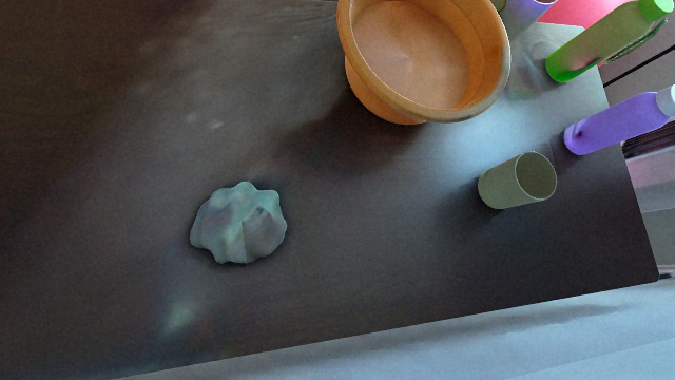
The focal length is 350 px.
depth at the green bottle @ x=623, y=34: 62 centimetres
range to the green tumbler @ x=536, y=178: 60 centimetres
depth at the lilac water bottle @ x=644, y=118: 58 centimetres
